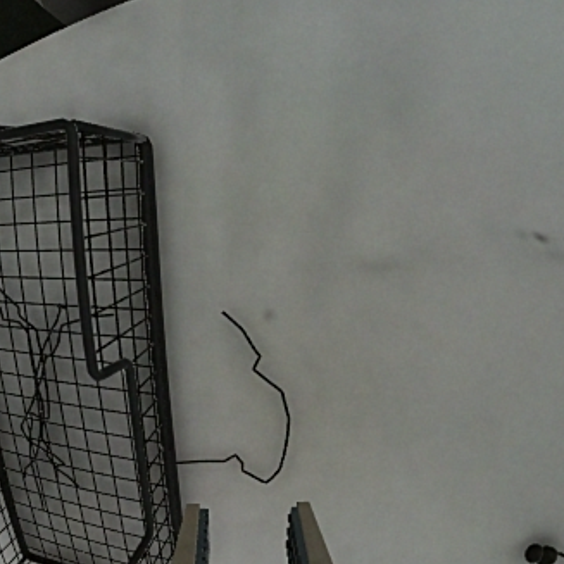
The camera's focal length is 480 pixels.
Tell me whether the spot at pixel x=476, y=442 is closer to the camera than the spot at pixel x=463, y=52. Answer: No.
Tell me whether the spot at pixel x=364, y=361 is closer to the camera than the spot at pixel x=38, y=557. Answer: Yes.
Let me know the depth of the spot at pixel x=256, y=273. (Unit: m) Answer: That's 0.187 m.
